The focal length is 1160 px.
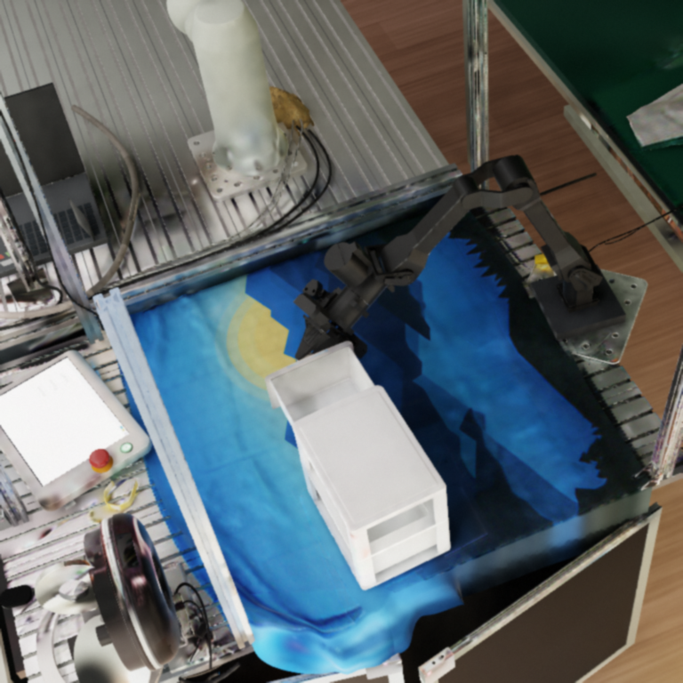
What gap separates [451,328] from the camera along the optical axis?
2289mm

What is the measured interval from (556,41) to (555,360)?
3.265 feet

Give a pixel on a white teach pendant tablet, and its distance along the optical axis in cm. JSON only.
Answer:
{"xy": [66, 446], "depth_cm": 215.2}

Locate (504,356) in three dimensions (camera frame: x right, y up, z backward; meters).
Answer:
(0.314, -0.028, -2.232)

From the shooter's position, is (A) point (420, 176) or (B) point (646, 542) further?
(A) point (420, 176)

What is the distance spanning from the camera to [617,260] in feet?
11.028

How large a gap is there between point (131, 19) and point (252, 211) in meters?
0.817

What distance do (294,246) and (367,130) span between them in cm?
34.7

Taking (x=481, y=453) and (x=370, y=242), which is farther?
(x=370, y=242)

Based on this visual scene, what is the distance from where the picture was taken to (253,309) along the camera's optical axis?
2.382 m

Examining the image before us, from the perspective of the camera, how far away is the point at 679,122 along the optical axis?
255.6 centimetres

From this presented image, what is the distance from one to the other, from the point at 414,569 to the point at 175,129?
122.6 centimetres

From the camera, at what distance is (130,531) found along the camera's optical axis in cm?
178.3

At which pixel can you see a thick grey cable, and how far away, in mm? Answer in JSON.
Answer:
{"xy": [127, 231], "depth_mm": 2442}

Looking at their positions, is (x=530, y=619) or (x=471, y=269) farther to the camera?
(x=471, y=269)

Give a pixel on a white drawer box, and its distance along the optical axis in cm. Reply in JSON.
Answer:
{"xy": [327, 403], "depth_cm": 207.6}

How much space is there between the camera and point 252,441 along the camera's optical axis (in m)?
2.171

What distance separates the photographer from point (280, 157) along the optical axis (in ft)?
8.259

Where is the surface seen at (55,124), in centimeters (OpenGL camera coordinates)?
(-61.7, 46.9, -249.8)

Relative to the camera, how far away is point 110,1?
9.913 ft
